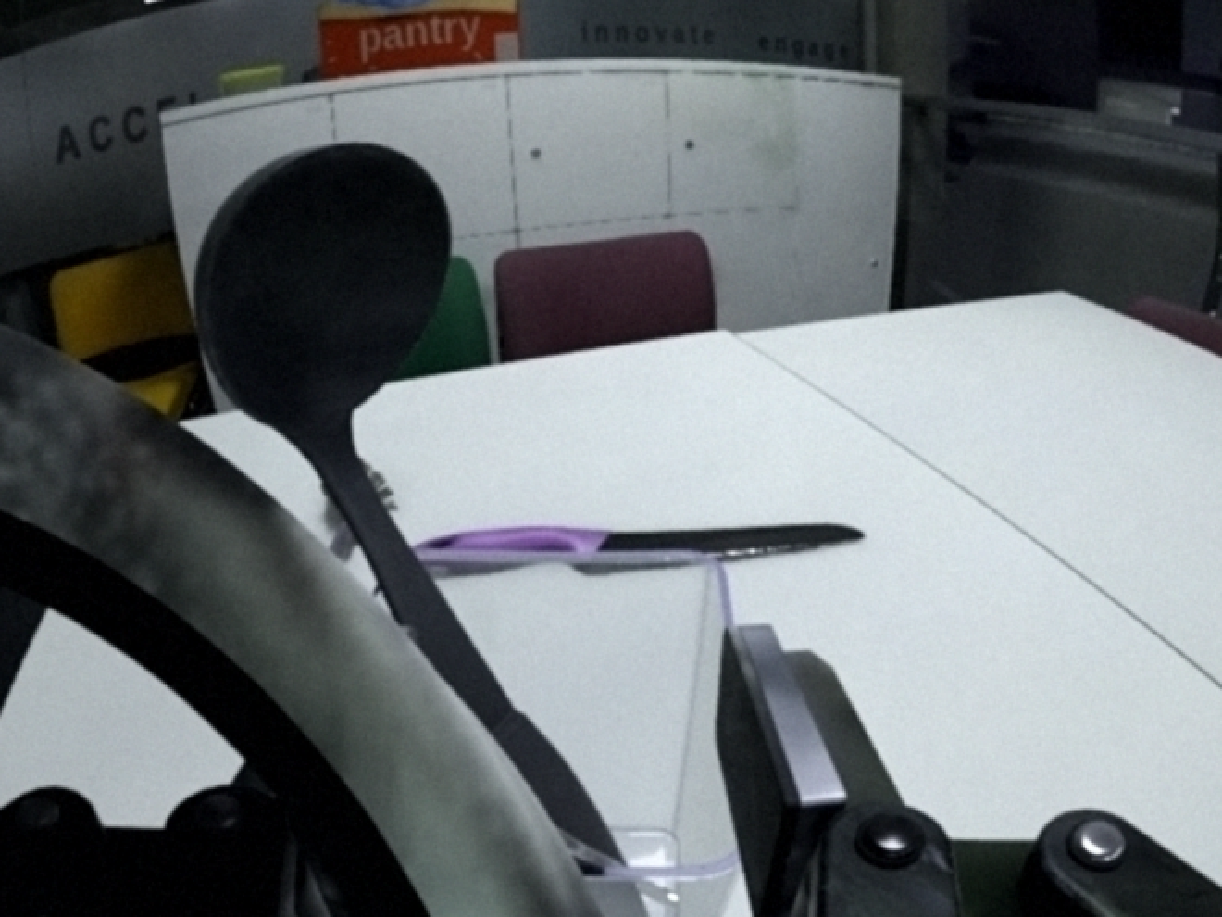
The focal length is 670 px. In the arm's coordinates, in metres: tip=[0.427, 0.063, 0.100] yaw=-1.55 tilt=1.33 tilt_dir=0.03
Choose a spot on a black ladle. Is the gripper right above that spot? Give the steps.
Black ladle: pixel (304, 312)
Going straight down, the gripper lands at: (592, 849)
Error right in the picture ~ -0.095 m
Error up in the picture ~ 0.140 m
Picture right, in the arm's axes = (cos(yaw), sin(yaw)) = (cos(-1.55), sin(-1.55)) = (0.021, -1.000)
Picture up, in the arm's axes = (-sin(yaw), cos(yaw)) = (1.000, 0.021)
Move = error right * picture right + error up * picture up = -0.095 * (0.021, -1.000) + 0.140 * (1.000, 0.021) = (0.138, 0.098) m
New position = tip + move = (0.427, 0.063) + (0.138, 0.098) = (0.565, 0.161) m
Distance to move = sqrt(0.138**2 + 0.098**2) = 0.169 m
Lined up (within 0.02 m)? 0.169 >= 0.02, so no
